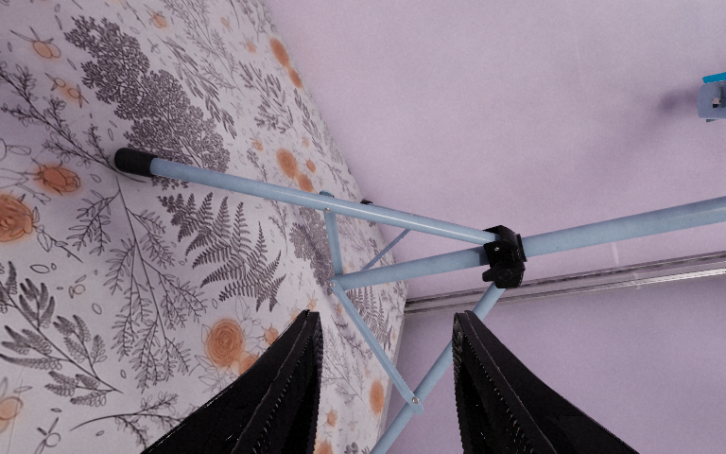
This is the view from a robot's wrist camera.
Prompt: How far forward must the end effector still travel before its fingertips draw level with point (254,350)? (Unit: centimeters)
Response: Around 14.5 cm

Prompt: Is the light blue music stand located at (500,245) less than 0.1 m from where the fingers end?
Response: No

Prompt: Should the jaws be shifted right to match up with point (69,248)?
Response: No

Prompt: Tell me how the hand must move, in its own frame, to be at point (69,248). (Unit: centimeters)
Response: Left: 20.1 cm, down: 4.2 cm, forward: 9.9 cm

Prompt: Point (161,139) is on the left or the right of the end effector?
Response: Left

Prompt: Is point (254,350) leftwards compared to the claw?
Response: Yes

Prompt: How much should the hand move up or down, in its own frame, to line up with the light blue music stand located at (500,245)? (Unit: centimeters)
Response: Down: 8.1 cm

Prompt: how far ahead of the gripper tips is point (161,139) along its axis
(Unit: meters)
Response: Around 0.208 m

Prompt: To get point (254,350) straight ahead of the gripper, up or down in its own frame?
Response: Down

